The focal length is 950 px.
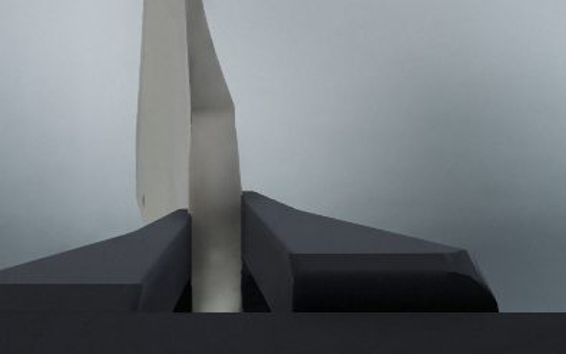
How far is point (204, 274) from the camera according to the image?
0.158 meters

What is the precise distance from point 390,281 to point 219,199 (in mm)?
64

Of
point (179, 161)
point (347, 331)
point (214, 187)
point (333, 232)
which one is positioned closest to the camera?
point (347, 331)

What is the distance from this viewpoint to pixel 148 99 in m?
0.343

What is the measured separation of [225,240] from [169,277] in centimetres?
3.5

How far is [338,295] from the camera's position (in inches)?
3.65

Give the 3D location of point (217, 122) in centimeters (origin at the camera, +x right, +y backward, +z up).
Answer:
(-1.1, -15.6, 0.9)

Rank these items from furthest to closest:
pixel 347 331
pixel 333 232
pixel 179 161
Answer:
pixel 179 161, pixel 333 232, pixel 347 331

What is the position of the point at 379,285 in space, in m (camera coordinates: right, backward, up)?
(0.009, -0.092, -0.010)

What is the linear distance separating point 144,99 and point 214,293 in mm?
204

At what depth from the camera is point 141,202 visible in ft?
1.188

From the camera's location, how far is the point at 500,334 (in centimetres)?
9.0

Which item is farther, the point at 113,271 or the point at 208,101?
the point at 208,101

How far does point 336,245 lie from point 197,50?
6.7 centimetres

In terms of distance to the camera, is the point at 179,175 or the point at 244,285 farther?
the point at 179,175

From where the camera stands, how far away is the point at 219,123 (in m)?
0.156

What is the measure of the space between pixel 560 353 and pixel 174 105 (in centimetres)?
21.4

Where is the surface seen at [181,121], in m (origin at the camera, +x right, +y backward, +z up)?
(-0.028, -0.258, 0.015)

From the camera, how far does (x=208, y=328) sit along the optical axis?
3.49 inches

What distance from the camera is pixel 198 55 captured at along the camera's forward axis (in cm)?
15.8

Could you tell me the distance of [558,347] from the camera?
8.8 cm

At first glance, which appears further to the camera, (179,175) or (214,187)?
(179,175)
